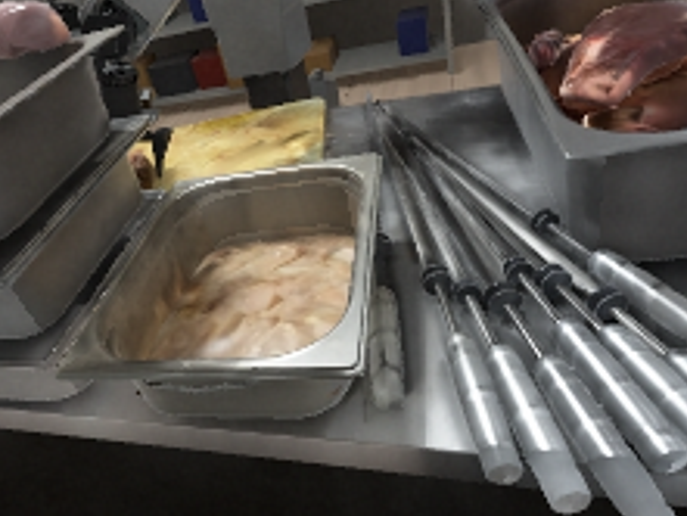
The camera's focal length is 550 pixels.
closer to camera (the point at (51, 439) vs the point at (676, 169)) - the point at (676, 169)
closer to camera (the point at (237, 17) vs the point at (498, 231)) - the point at (498, 231)
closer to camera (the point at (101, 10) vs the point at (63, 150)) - the point at (63, 150)
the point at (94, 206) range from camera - 54 cm
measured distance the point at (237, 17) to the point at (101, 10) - 52 cm
